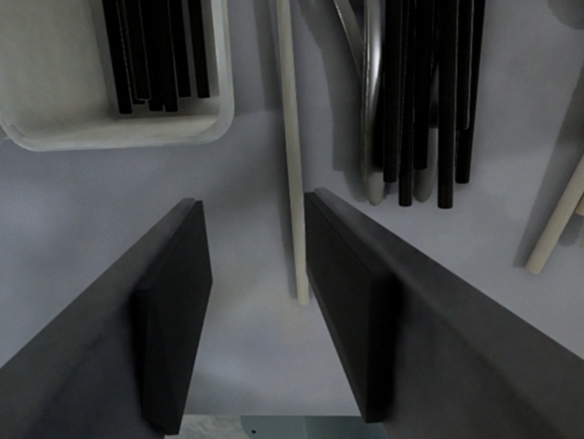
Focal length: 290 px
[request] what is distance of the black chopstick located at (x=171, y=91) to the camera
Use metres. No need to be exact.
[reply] Looks like 0.14 metres.
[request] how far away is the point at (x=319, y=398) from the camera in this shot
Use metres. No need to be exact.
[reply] 0.24 metres, roughly.
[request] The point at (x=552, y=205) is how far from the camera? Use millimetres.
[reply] It's roughly 194 millimetres from the lens.
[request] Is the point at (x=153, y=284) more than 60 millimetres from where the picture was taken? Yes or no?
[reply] no
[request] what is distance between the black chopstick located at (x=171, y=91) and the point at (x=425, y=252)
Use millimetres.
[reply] Around 179 millimetres, point to point.
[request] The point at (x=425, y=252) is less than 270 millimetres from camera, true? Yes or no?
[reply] yes
